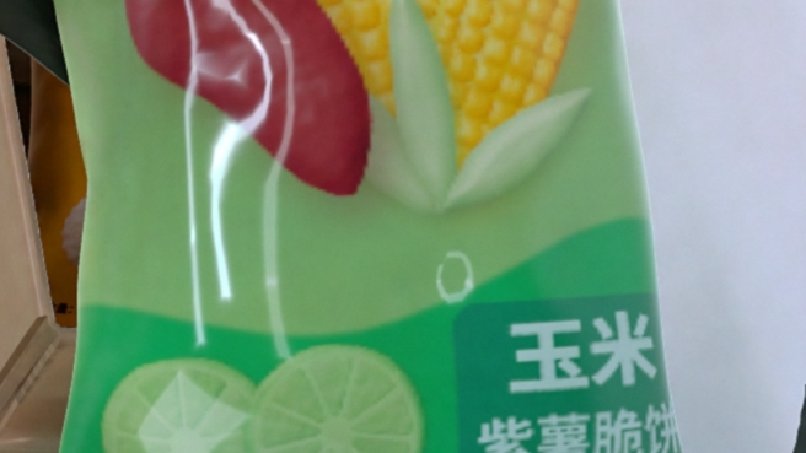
Prompt: Which way should the end effector shift to line up with the spot at (742, 426), left or right?
Response: right

Prompt: how much further forward from fingertips to the spot at (742, 426)
Use m.
Response: 0.217

Prompt: Going by the picture from the wrist, should the gripper shift up or shift down to point at the spot at (324, 243)?
Response: up

